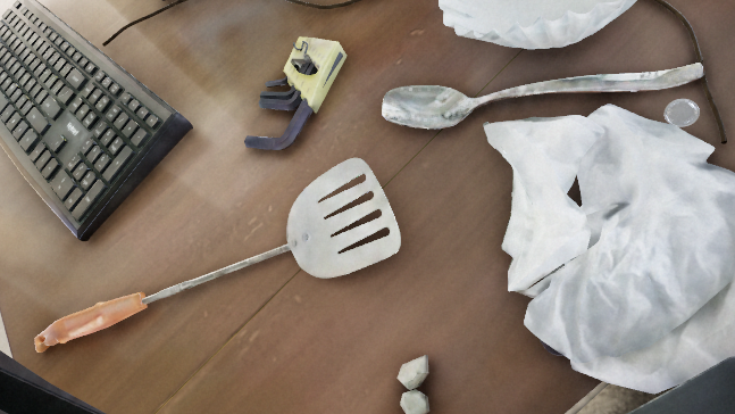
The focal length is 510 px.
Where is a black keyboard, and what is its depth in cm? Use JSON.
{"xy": [69, 151], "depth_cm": 48.2}
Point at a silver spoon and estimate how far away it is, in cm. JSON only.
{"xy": [441, 101], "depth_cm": 37.5}
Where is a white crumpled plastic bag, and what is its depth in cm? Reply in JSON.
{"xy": [624, 297], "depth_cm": 23.6}
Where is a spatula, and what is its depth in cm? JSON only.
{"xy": [302, 238], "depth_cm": 35.0}
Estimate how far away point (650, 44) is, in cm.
34.1
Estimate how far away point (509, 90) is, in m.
0.35
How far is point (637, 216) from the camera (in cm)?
26.2
